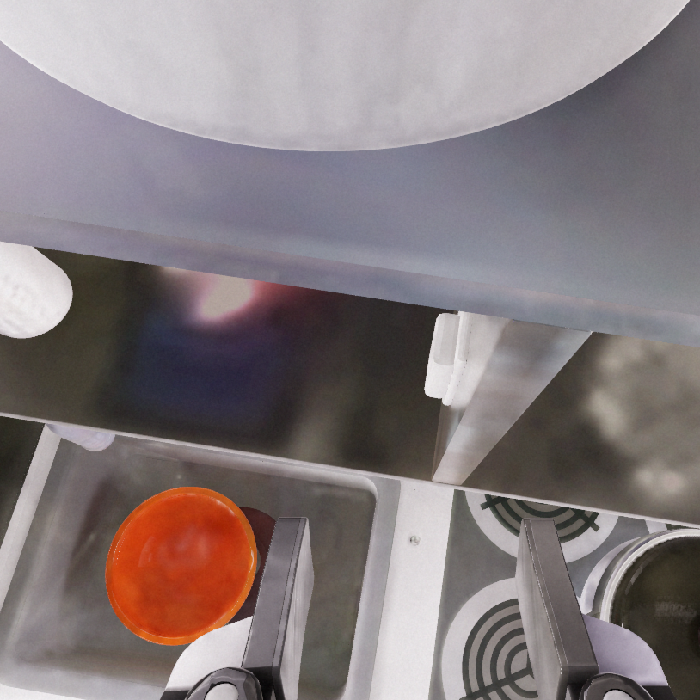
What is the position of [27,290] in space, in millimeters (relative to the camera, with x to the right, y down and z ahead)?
(-118, -21, 230)

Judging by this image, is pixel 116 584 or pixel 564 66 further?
pixel 116 584

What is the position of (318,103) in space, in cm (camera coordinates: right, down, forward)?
(-0.3, -2.5, 6.3)

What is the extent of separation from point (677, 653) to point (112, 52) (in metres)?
0.374

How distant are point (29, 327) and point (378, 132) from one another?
21.8 cm

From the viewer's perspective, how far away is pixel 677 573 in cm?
31.9

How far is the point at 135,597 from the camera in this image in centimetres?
44.6

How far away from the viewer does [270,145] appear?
0.235 ft

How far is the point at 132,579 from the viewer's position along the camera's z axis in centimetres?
45.3

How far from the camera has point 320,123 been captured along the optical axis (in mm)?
65

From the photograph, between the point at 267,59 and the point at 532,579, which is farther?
the point at 532,579

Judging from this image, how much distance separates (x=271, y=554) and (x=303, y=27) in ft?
0.318

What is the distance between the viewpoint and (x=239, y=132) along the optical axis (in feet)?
0.226

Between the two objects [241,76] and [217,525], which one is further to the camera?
[217,525]

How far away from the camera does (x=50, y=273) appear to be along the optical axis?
0.793 ft

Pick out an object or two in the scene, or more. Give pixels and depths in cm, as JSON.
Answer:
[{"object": "orange bowl", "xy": [182, 543], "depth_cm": 48.0}]

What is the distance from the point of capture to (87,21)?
2.34 inches
